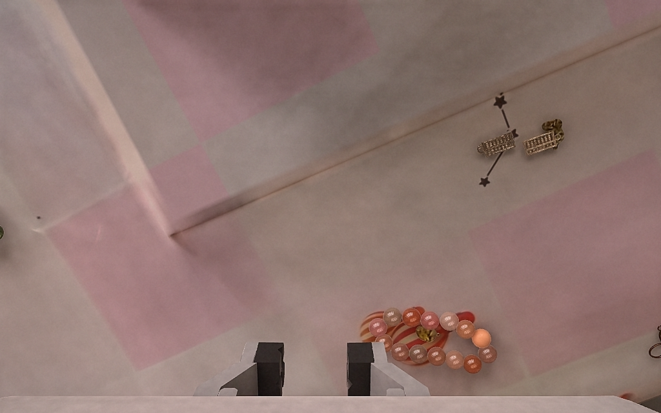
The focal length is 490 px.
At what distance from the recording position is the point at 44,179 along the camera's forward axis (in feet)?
0.880

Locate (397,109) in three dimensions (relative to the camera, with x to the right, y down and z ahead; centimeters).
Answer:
(3.4, -5.0, 25.1)

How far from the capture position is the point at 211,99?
253 millimetres

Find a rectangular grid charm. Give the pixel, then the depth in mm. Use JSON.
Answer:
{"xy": [485, 151], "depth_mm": 252}

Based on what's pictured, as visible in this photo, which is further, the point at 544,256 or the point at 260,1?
the point at 544,256

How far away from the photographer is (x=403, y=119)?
252mm

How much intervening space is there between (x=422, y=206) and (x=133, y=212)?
0.158 meters

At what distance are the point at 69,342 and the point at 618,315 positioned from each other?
31.8 centimetres

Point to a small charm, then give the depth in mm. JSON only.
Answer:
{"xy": [549, 128], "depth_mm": 249}

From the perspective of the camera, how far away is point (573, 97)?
0.246 metres

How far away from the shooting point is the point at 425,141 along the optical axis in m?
0.255

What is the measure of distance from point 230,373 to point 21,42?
203 millimetres

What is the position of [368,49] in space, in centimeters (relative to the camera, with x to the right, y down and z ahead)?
(1.9, -7.8, 24.4)

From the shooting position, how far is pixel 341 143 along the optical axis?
25.6 centimetres

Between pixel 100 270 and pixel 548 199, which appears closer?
pixel 548 199

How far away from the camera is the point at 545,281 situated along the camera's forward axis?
0.271 m

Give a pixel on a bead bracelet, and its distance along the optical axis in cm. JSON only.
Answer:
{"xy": [465, 331], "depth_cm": 27.0}

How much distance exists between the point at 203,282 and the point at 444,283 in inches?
5.36

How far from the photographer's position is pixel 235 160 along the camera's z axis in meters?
0.261

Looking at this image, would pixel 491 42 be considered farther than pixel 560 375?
No
